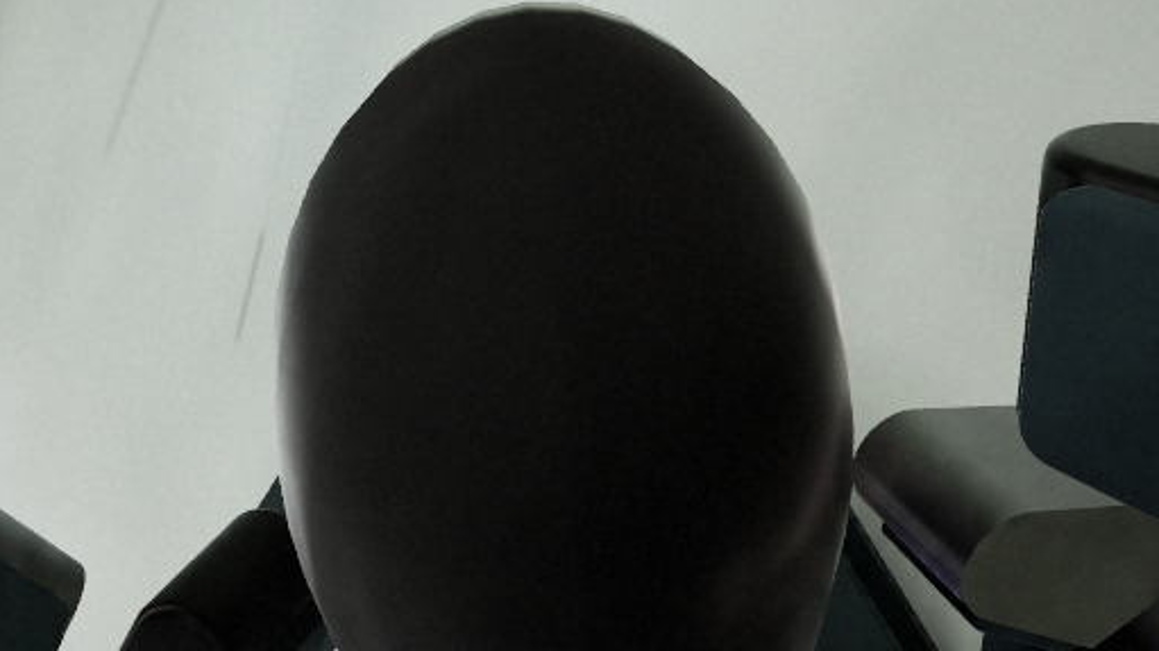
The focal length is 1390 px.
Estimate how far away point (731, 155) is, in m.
0.14
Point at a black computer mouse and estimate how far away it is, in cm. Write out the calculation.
Location: (488, 432)
Endpoints: (274, 326), (843, 326)
Size in the image = 843 - 274 = 569 px
Actual size ~ 6.3 cm
Distance from the camera = focal length * actual size / size in the image = 1390 * 6.3 / 569 = 15.4 cm
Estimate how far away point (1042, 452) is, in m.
0.10
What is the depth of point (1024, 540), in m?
0.15
